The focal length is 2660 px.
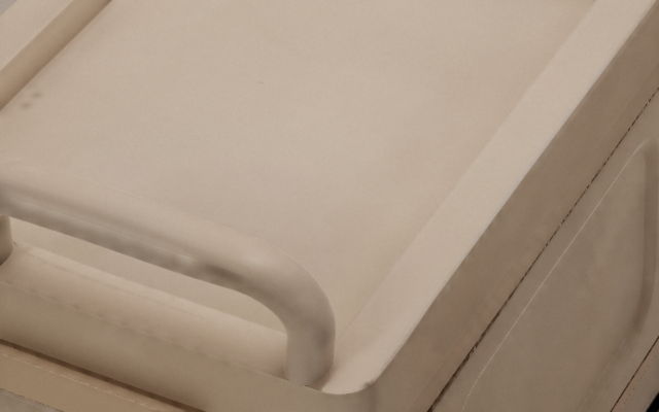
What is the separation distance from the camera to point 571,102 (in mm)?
1042

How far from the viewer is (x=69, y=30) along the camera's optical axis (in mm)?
1128

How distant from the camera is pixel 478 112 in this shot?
1081mm

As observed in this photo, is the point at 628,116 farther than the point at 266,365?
Yes

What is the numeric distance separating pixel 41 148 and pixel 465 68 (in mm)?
179

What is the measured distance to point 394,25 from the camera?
3.706ft

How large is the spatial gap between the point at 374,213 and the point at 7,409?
0.528 ft

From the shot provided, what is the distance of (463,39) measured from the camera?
3.673ft

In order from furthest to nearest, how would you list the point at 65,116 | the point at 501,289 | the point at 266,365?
1. the point at 65,116
2. the point at 501,289
3. the point at 266,365

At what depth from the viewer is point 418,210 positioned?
103.6cm

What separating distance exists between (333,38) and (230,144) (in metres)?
0.081

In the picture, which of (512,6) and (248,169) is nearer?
(248,169)

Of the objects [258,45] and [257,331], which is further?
[258,45]

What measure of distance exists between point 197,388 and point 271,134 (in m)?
0.154

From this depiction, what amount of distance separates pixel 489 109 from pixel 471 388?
125mm

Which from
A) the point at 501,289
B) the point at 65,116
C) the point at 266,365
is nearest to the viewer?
the point at 266,365

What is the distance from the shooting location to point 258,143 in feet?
3.517

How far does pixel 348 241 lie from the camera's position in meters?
1.024

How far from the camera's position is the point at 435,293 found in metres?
0.961

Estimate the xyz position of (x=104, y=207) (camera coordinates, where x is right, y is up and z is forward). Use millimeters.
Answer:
(-79, -1, 931)

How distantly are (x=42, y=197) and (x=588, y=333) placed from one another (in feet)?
1.003

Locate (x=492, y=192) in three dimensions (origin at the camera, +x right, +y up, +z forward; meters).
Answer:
(0.062, 0.005, 1.002)

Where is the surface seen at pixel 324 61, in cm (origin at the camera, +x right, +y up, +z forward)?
(-0.2, 6.0, 111.2)
